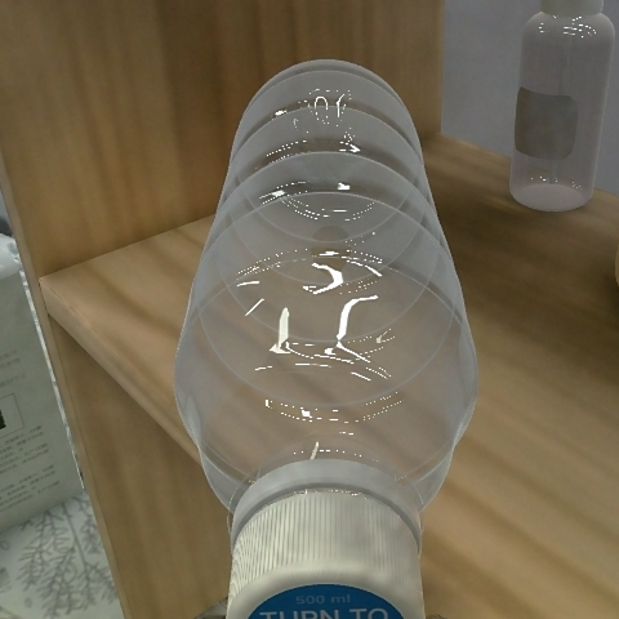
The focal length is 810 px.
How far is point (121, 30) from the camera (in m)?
0.266
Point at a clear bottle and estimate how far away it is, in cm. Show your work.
Position in the image: (561, 107)
Edge pixels: (516, 100), (604, 108)
Span in the image = √((604 − 516)² + (108 − 100)²) = 88 px
True span ≈ 3.1 cm
Distance = focal length × true span / span in the image = 810 × 3.1 / 88 = 28.5 cm
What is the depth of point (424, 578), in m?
0.169
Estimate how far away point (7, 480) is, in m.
0.453
